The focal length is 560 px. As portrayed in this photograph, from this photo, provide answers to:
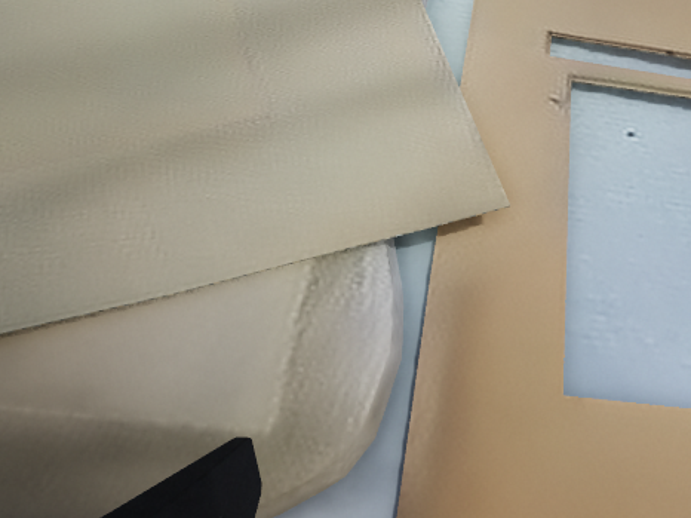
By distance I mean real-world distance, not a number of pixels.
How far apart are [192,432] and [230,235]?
83 millimetres

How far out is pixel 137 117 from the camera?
0.980 feet

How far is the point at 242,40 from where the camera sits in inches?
12.60

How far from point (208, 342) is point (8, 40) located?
0.606 ft

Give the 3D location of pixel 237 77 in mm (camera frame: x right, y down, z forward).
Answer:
(-45, -88, 308)

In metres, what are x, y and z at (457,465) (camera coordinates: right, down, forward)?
(0.048, 0.086, 0.222)

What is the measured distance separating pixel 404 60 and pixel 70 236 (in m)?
0.176

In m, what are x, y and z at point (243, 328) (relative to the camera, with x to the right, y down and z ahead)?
(-0.036, 0.030, 0.248)

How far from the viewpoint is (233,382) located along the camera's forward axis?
0.239 meters

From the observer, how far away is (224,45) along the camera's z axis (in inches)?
12.56

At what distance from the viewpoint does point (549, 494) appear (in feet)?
0.688

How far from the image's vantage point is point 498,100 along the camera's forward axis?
1.025 feet

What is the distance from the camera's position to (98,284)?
0.849ft

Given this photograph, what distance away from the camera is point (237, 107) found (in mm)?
299

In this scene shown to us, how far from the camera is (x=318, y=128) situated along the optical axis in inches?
11.42
